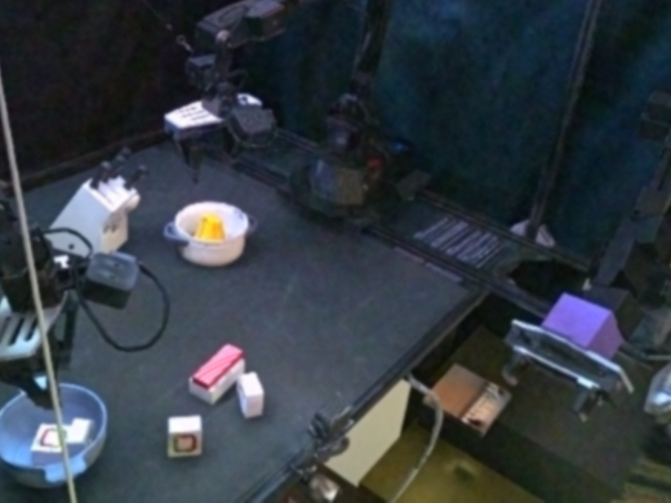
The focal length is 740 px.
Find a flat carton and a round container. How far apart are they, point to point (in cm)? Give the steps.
Flat carton: pixel (465, 405), depth ≈ 129.3 cm
Round container: pixel (234, 246), depth ≈ 117.1 cm
Gap in the image plane ≈ 48.9 cm
Depth gap = 129.3 − 117.1 = 12.2 cm
Total distance = √(gap in the image plane² + depth gap²) = √(48.9² + 12.2²) = 50.4 cm
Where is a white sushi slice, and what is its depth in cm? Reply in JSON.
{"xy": [248, 383], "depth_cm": 90.3}
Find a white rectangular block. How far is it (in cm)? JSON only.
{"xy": [237, 368], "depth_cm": 95.2}
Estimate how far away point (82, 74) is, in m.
1.355
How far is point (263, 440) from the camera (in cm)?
87.8
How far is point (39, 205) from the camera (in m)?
1.290
